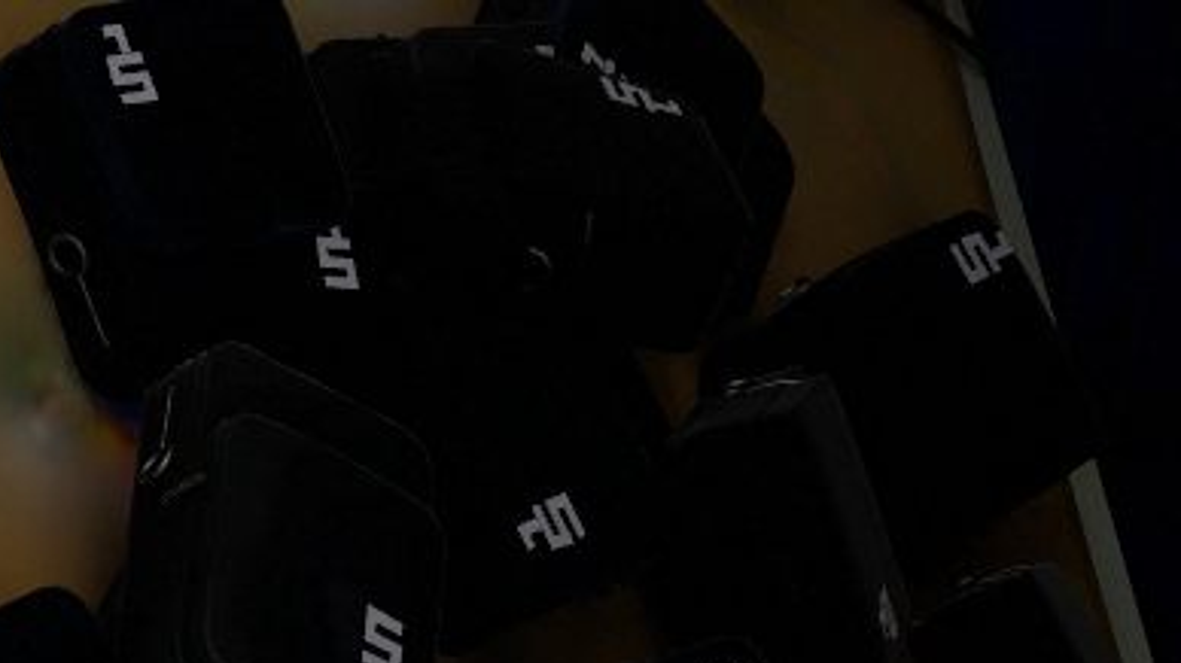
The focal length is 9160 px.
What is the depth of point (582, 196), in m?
4.123
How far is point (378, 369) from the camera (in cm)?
411.2
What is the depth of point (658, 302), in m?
4.157
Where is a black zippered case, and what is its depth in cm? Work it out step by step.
Pixel: (281, 658)
Edges: (124, 558), (441, 593)
Size in the image = √((441 − 124)² + (593 − 558)²) = 319 px
Actual size ≈ 14.1 cm
Distance = focal length × actual size ÷ size in the image = 9160 × 14.1 ÷ 319 = 404.9 cm
